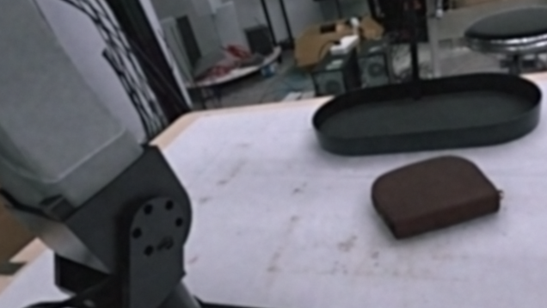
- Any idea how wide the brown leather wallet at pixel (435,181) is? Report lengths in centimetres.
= 10.9
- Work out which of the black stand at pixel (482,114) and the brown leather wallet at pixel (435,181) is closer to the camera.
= brown leather wallet
